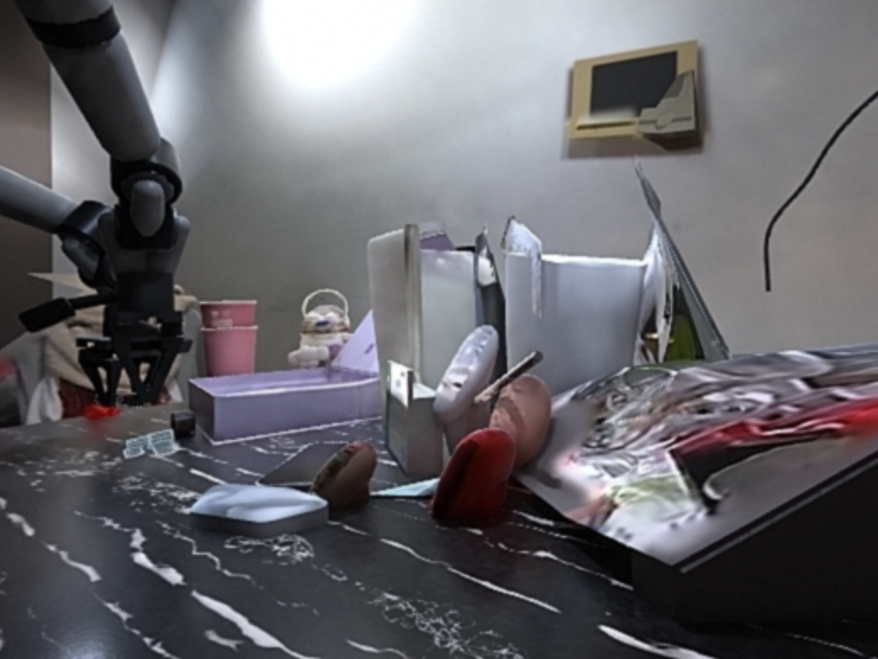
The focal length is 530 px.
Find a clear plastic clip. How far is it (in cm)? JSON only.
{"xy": [154, 440], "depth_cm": 60.3}
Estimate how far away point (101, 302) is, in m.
0.580
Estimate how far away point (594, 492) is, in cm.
35.7
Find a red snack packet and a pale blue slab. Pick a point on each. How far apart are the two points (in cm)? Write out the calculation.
Red snack packet: pixel (474, 457), depth ≈ 36.9 cm
Pale blue slab: pixel (258, 518), depth ≈ 36.1 cm
Offset in the image plane ≈ 15.3 cm
Depth offset = 36.9 − 36.1 = 0.8 cm
Distance = √(offset in the image plane² + depth offset²) = √(15.3² + 0.8²) = 15.3 cm
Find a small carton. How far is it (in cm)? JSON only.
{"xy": [415, 410], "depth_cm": 48.5}
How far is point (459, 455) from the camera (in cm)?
37.3
